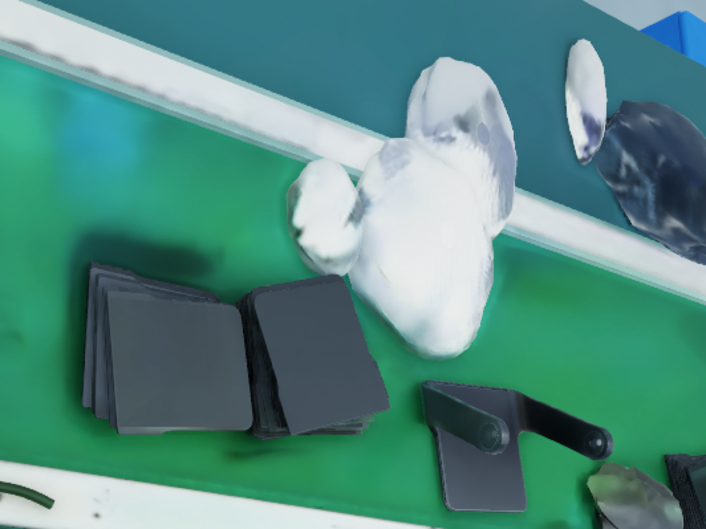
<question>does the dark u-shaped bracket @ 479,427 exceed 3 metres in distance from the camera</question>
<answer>No</answer>
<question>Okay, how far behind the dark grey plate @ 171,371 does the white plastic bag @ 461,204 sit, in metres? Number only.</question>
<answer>0.28</answer>
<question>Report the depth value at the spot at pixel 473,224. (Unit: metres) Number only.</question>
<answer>1.34</answer>
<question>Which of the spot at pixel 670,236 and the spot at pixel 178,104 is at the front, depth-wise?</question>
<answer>spot at pixel 178,104</answer>
